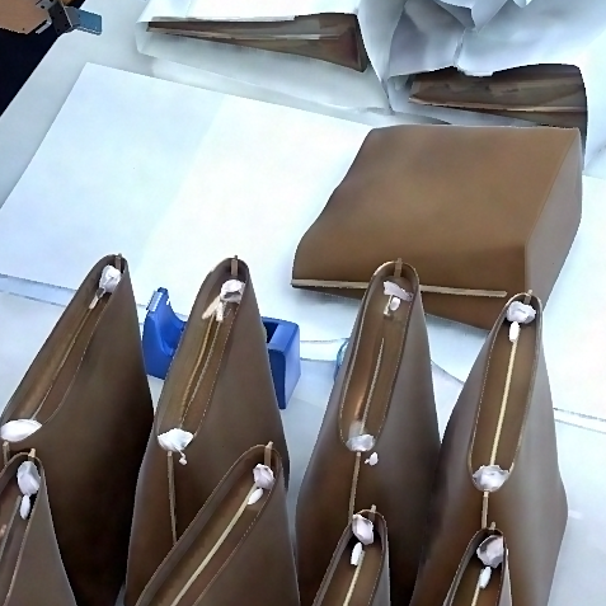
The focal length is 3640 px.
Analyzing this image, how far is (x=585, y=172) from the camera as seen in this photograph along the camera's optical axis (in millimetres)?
4755

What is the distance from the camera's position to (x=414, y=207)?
4.48 meters

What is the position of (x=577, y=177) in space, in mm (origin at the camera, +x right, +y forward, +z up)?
(345, 4585, 158)

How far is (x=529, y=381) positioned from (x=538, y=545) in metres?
0.18

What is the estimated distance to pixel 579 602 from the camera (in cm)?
418.6

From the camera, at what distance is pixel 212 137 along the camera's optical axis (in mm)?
4750

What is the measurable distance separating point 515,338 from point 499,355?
2.6 centimetres

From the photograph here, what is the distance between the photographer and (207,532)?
12.642ft

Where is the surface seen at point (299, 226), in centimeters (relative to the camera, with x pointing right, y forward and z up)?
(-0.5, 463.0, 9.7)

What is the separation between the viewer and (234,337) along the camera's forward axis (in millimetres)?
4065

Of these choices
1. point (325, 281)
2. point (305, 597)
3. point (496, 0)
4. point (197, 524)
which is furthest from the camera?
point (496, 0)

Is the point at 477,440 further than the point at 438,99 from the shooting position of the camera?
No

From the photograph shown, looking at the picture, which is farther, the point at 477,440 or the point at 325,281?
the point at 325,281

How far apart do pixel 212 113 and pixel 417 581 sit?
3.040 feet

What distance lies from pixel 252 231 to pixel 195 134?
204 millimetres

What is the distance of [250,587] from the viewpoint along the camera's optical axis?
3.85 metres

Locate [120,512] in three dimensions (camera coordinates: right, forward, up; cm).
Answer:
(-20.7, 412.0, -23.7)

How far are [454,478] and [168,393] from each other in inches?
12.93

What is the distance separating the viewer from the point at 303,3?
4.79 m

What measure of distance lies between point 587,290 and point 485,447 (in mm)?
644

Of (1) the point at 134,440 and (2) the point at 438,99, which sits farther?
(2) the point at 438,99

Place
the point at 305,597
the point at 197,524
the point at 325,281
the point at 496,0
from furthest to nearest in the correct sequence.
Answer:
the point at 496,0 > the point at 325,281 > the point at 305,597 > the point at 197,524

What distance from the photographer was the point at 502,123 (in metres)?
4.82
